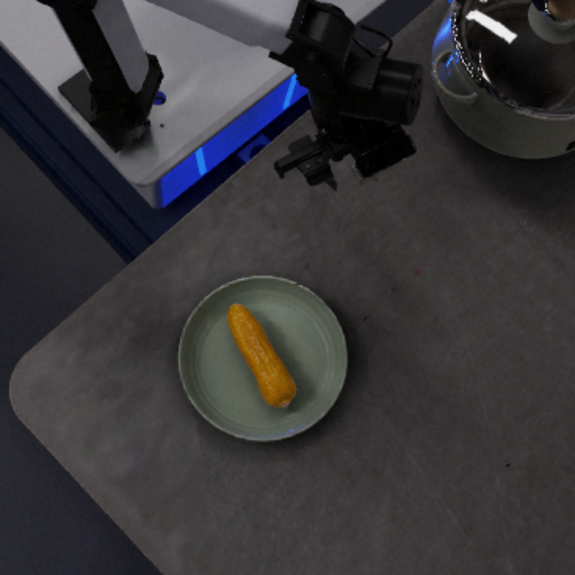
Estimate depth: point (539, 195). Answer in feet. A rough figure will do. Number only.
5
How much is the distance from point (88, 328) to point (500, 560)? Answer in feet. A rough figure will do. Number only.
2
what is distance of point (472, 220) to the camera
Answer in feet. A rough figure will do. Number only.
5
Does the gap between the lens and the corn cob at (246, 342) exceed 3ft? Yes or no?
yes
Between point (44, 563) and point (33, 5), what's closest to the camera?
point (33, 5)
Distance between point (44, 563) and the corn cob at (246, 342) please
Answer in feet. A rough figure will do. Number only.
3
I want to know how far point (472, 220) is from point (33, 5). Answer in feet. A rough figure will do. Number only.
2
